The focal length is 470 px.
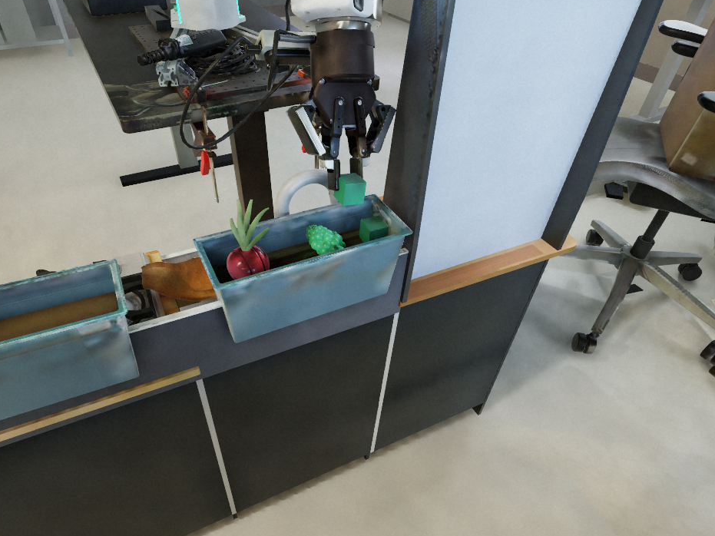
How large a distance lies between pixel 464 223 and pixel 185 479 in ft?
2.153

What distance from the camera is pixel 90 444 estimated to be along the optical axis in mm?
634

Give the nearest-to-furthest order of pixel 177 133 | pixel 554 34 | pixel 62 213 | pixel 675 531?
pixel 554 34 → pixel 675 531 → pixel 62 213 → pixel 177 133

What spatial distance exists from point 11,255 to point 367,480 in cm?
150.0

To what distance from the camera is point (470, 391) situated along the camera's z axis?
114.3cm

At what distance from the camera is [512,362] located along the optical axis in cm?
142.1

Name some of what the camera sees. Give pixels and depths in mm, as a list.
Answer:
- red radish (246, 266): 549 mm

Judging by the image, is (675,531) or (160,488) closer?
(160,488)

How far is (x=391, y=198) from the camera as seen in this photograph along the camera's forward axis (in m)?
0.701

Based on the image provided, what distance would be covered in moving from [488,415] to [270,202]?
32.88 inches

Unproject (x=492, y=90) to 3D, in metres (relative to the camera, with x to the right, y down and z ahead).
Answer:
(0.175, -0.228, 0.633)

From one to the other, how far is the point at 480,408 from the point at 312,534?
53.8 centimetres

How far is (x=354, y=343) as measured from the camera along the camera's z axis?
2.593 feet

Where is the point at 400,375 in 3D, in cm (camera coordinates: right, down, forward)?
(8.6, 21.8, 93.3)

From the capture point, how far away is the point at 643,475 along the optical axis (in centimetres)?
116.6

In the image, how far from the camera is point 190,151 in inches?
83.66

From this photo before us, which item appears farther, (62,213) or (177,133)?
(177,133)

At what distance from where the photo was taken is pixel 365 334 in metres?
0.789
